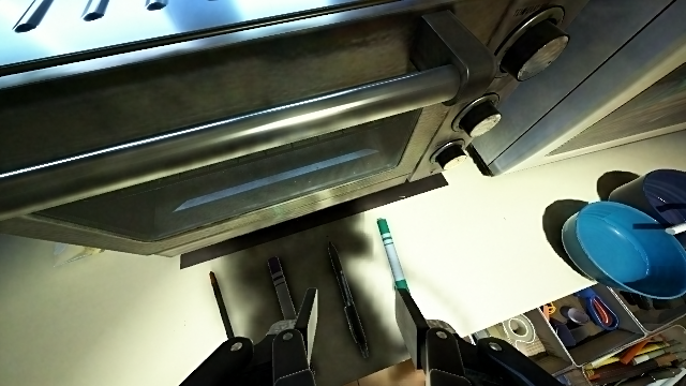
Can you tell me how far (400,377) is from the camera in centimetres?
93.5

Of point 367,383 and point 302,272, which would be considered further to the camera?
point 367,383

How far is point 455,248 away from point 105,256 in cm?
51.9

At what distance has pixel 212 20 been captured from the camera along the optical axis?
0.300 feet

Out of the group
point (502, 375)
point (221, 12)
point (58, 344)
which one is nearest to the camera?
point (502, 375)

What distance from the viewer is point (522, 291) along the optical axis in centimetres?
26.3

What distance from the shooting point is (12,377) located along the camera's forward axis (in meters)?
0.237

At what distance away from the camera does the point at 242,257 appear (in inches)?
11.48

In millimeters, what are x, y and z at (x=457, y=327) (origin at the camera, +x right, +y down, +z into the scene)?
(142, 168, 248)

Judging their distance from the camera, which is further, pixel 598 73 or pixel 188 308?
pixel 188 308

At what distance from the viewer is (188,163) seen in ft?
0.258

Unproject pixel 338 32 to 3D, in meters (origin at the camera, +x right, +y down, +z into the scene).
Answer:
(-0.002, -0.078, 0.096)

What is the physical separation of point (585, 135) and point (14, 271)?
2.614ft

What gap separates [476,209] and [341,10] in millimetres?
325

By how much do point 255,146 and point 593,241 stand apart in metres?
0.451

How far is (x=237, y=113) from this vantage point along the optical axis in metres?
0.116

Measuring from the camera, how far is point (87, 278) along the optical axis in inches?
11.21
